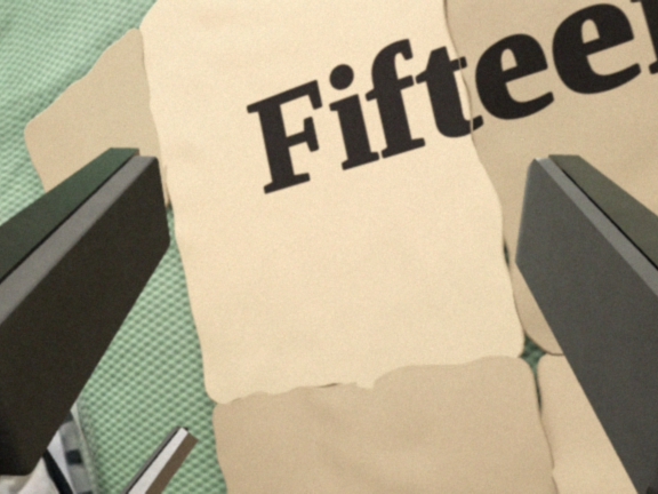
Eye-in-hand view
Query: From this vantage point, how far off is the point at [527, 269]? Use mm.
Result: About 75 millimeters.
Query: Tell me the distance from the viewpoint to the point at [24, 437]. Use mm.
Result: The depth is 45 millimeters.
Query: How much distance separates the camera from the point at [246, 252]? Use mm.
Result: Its depth is about 356 millimeters.
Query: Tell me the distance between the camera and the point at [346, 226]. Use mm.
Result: Around 329 millimeters.
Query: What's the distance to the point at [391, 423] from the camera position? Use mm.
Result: Depth: 317 millimeters.
